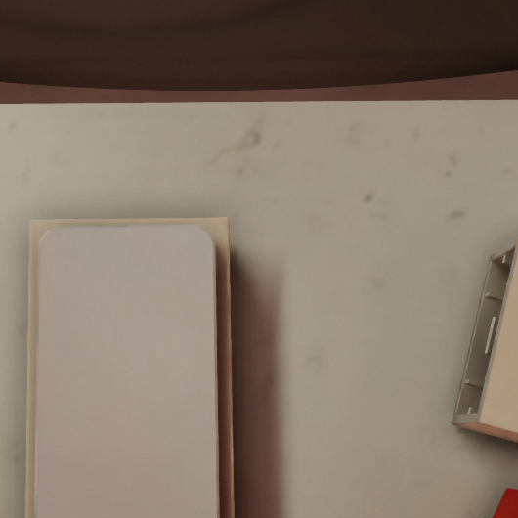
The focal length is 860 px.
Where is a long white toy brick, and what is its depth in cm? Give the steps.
Position in the image: (104, 507)
Edges: (26, 428), (232, 425)
Apparent size = sqrt((232 - 26)^2 + (428 - 425)^2) = 206 px
Actual size ≈ 3.2 cm
Distance from the camera = focal length * actual size / apparent size = 860 * 3.2 / 206 = 13.4 cm
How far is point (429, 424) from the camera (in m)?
0.15
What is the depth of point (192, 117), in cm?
15.9
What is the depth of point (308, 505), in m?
0.15
